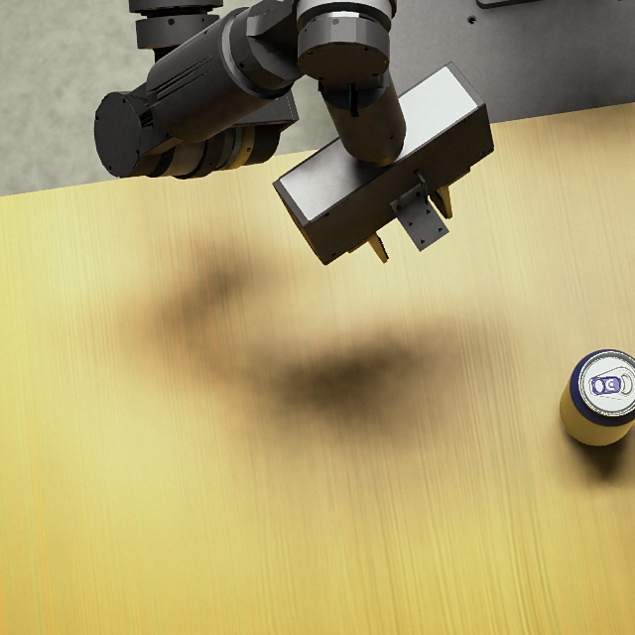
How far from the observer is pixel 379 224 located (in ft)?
3.765

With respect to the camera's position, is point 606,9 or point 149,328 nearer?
point 149,328

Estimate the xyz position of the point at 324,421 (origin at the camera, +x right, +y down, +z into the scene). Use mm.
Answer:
(7, 94, 1386)

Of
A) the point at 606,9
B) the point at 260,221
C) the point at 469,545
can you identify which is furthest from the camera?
the point at 606,9

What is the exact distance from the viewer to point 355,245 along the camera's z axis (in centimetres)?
115.4

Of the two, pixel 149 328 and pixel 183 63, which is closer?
pixel 183 63

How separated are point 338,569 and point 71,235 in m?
0.402

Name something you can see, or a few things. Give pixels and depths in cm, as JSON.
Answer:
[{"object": "pop can", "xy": [585, 393], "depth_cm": 126.5}]

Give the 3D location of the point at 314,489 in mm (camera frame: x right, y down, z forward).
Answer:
(-3, 154, 1371)

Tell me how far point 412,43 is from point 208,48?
929mm

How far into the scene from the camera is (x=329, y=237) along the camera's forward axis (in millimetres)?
1116

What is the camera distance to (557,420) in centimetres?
137.4

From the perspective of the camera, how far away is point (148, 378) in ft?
4.614

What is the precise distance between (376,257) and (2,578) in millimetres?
448

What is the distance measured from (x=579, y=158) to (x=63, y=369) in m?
0.520

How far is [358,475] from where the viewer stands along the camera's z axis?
1372 millimetres

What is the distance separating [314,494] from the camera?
1.370 metres

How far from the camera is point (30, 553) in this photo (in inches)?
54.00
